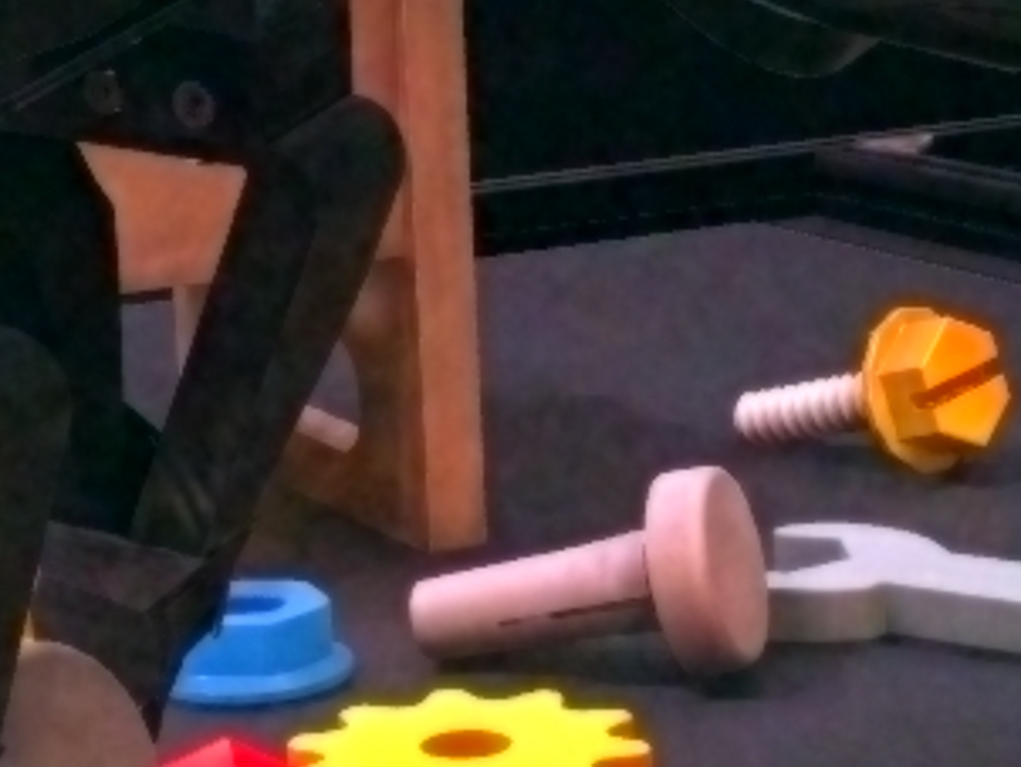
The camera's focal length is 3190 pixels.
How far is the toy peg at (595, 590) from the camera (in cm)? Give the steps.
Actual span ≈ 5.9 cm
Edges: (413, 624), (763, 560)
Apparent span = √((763 - 413)² + (624 - 560)²) = 356 px
Depth = focal length × actual span / apparent span = 3190 × 5.9 / 356 = 52.9 cm
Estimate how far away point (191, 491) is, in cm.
35.7
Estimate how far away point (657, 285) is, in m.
0.87
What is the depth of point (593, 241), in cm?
93.7
